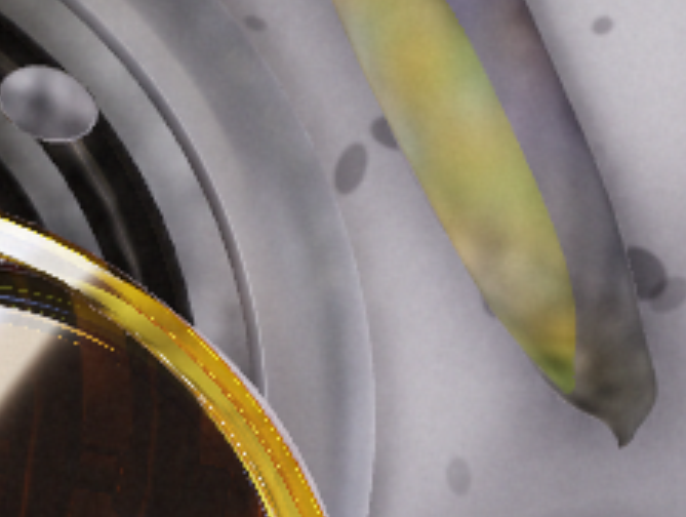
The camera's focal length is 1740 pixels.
From where this photo was taken, how far away is the spot at pixel <552, 407>?
=> About 18.8 cm from the camera.
Give the depth of the spot at pixel <512, 216> relative to the camera.
=> The depth is 17.8 cm.
How far back from the lens is the spot at pixel <453, 370>?
=> I'd estimate 18.8 cm.
Find the depth of the spot at pixel <589, 463>.
=> I'd say 18.7 cm.
How far from the camera would you say the spot at pixel <367, 321> is?
=> Close to 18.9 cm.
camera to the spot at pixel <395, 515> distance pls
=> It's 18.9 cm away.
Measure the straight-line distance from the spot at pixel <552, 407> to the spot at pixel <395, 515>.
=> 2.1 cm or so.
